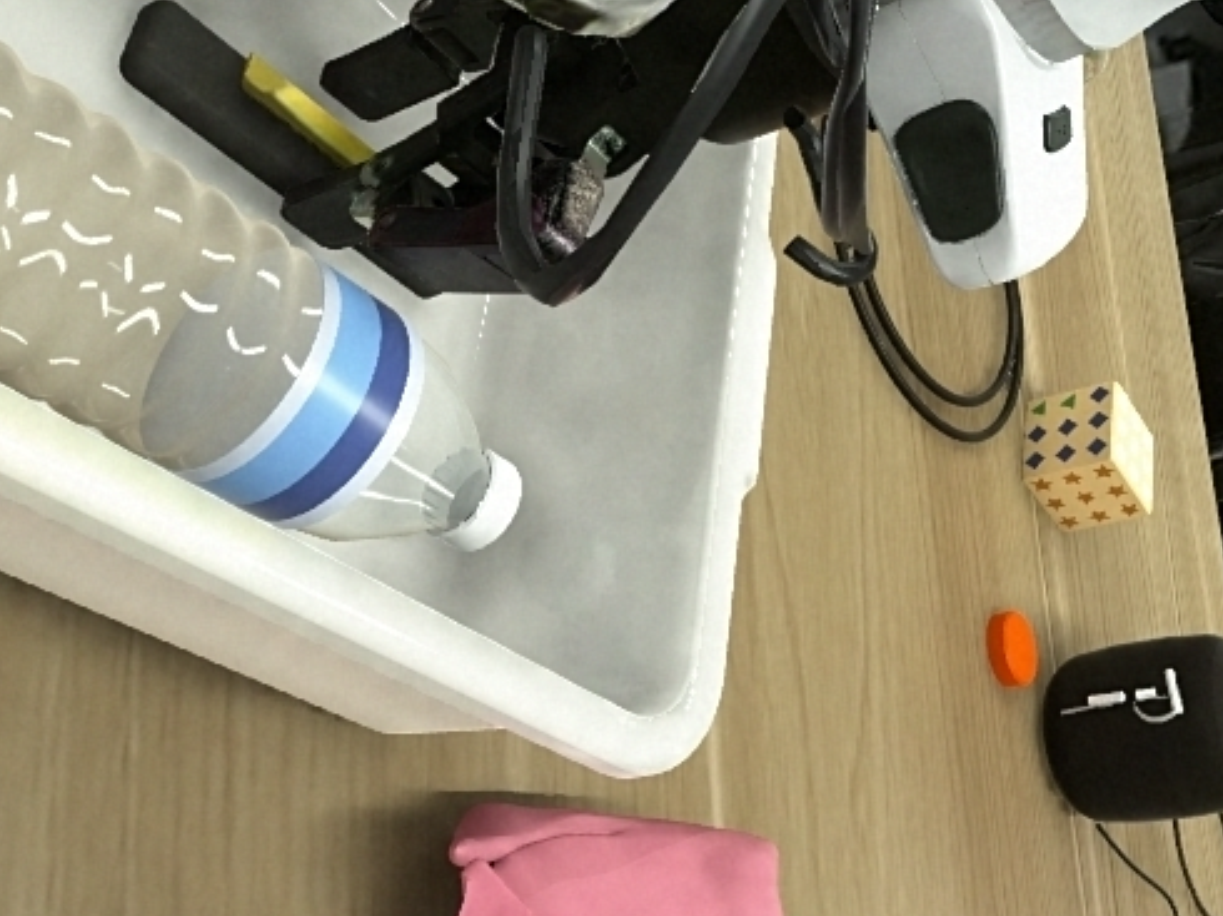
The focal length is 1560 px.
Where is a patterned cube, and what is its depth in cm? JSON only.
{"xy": [1062, 448], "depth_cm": 86.8}
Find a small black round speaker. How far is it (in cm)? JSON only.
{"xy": [1186, 730], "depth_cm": 76.8}
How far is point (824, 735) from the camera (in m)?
0.633
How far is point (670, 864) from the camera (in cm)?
43.8
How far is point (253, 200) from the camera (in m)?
0.435
